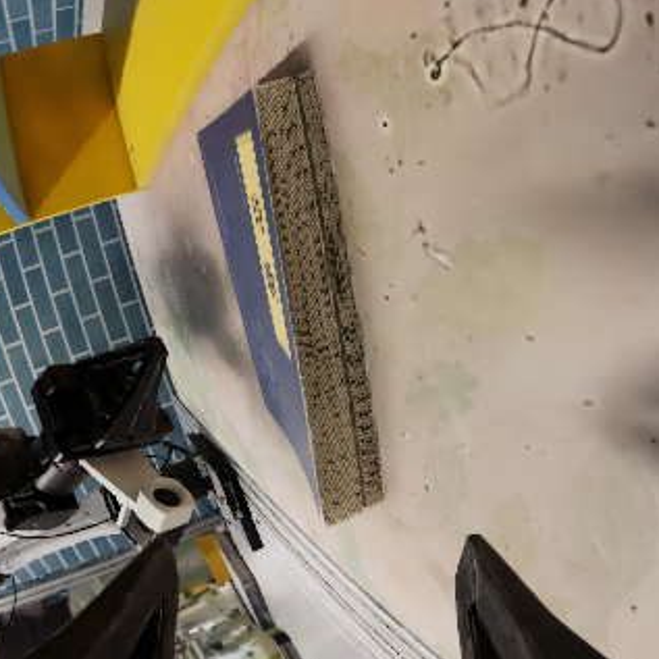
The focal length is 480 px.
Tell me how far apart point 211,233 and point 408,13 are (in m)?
0.236

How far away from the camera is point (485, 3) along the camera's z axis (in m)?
0.085

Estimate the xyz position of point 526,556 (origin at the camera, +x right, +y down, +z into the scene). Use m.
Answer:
(0.066, 0.075, 0.137)

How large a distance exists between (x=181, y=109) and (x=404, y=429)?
23.4 cm

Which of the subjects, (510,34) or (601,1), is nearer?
(601,1)

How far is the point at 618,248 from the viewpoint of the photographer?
0.272ft

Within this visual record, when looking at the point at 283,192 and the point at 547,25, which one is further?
the point at 283,192

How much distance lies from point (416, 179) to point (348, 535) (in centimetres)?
23.2

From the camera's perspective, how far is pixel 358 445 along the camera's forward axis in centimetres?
19.9

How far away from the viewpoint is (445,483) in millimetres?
167

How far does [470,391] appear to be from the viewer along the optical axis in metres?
0.139

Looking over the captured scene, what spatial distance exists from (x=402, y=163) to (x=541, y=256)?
51 mm

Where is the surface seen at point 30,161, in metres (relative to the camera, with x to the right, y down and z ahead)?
(-0.305, -0.174, 0.398)

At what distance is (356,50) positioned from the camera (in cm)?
12.7

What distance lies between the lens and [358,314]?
0.596 feet

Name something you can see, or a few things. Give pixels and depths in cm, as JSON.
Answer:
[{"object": "book", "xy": [327, 420], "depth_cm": 18.9}]

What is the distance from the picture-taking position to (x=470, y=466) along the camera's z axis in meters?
0.150

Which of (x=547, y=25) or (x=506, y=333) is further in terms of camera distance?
(x=506, y=333)
